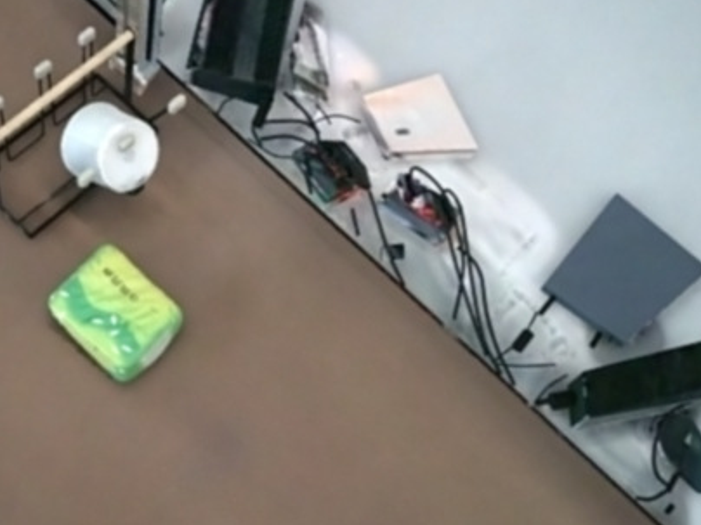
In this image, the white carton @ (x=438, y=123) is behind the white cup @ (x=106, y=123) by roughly 1 ft.
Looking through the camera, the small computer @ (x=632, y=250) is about 5 ft away.
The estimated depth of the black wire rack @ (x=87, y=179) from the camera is 4 ft.
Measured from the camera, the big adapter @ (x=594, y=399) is 4 ft away.
